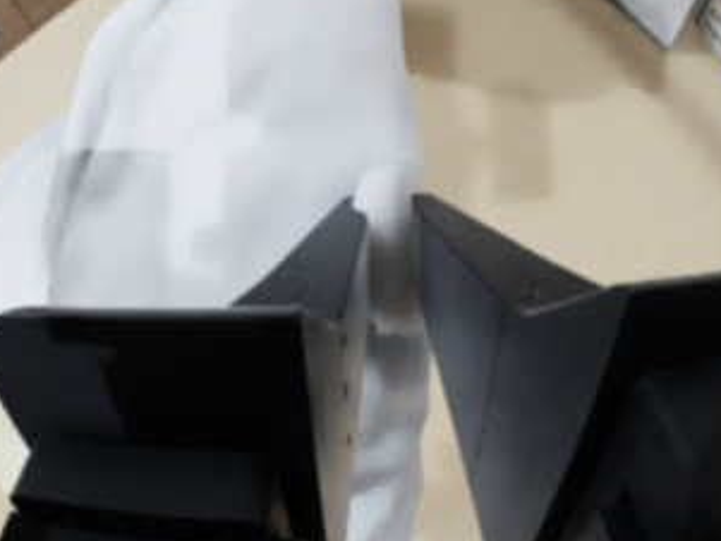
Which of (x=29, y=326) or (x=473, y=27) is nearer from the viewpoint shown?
(x=29, y=326)

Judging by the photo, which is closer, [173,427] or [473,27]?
[173,427]

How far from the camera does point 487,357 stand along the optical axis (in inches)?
2.72

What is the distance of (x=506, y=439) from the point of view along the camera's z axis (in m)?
0.065

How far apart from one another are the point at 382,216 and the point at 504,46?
354 millimetres

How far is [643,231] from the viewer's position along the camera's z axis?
33.5 centimetres

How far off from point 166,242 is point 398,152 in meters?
0.058

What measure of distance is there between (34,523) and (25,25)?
0.780 m

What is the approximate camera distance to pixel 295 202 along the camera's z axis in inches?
4.51

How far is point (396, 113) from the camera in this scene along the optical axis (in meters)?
0.115

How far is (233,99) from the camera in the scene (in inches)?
4.69

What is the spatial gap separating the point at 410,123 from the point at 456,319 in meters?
0.054

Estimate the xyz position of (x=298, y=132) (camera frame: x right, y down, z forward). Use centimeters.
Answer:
(-1.4, -3.0, 11.6)

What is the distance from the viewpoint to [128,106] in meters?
0.121

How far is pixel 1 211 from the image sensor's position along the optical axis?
137 mm

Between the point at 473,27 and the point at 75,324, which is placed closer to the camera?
the point at 75,324

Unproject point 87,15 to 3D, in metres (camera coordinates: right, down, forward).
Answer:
(-0.283, -0.259, 0.468)

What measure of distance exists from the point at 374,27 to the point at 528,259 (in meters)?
0.077

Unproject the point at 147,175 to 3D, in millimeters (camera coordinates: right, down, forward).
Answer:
(-51, -22, 123)

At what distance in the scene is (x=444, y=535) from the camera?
0.299 meters
